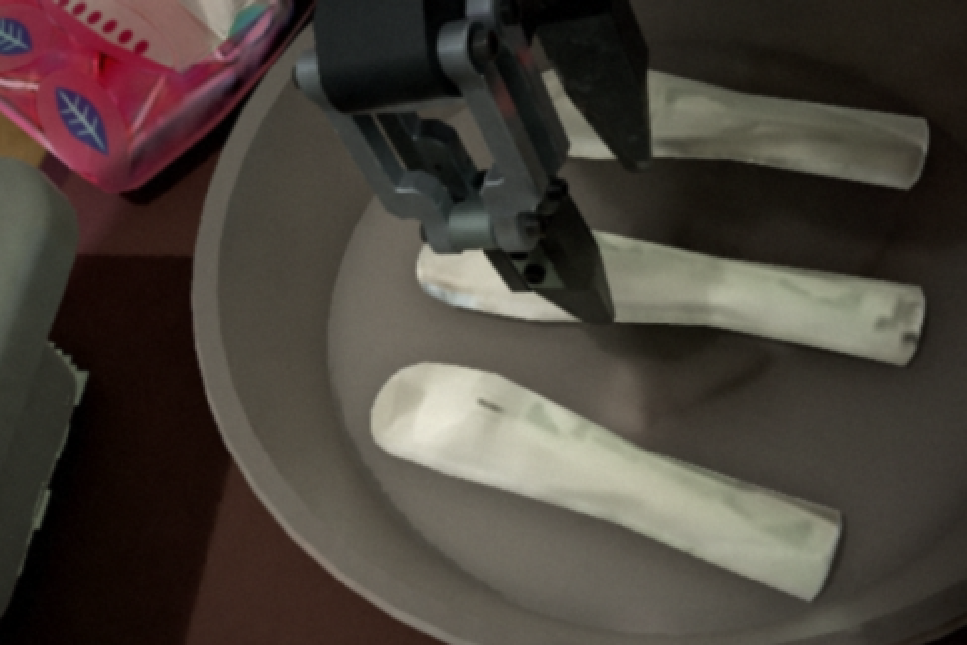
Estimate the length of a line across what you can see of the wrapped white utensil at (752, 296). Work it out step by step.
True span ≈ 2.1 cm
Edge pixels: (746, 333), (758, 264)
Apparent span = sqrt((758 - 746)^2 + (333 - 264)^2) = 70 px
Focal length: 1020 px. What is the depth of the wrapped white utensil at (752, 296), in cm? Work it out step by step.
Depth = focal length * true span / apparent span = 1020 * 2.1 / 70 = 30.6 cm
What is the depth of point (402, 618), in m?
0.233
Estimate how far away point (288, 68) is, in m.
0.320
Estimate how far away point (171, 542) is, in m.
0.326
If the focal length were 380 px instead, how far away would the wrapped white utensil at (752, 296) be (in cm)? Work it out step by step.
Depth = focal length * true span / apparent span = 380 * 2.1 / 70 = 11.4 cm
